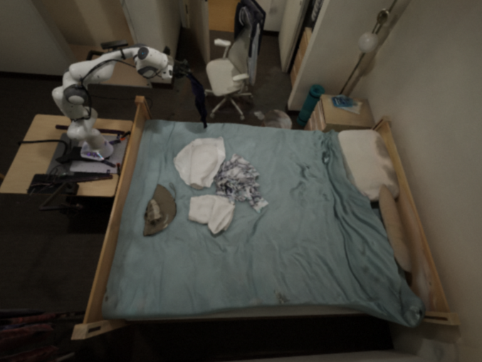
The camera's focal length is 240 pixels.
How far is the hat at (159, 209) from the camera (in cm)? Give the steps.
Actual size ≈ 33.4 cm
Edge pixels: (159, 231), (161, 185)
Size in the image = sqrt((161 - 159)^2 + (231 - 185)^2) = 46 px
Depth = focal length * actual size / size in the image = 240 * 33.4 / 46 = 174.3 cm
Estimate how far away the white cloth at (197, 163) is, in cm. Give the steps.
Actual size ≈ 37.2 cm
Edge pixels: (175, 166), (223, 161)
Size in the image = sqrt((223 - 175)^2 + (166 - 161)^2) = 48 px
Depth = focal length * actual size / size in the image = 240 * 37.2 / 48 = 186.0 cm
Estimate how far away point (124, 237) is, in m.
1.593
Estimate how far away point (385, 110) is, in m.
2.355
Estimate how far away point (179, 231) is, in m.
1.674
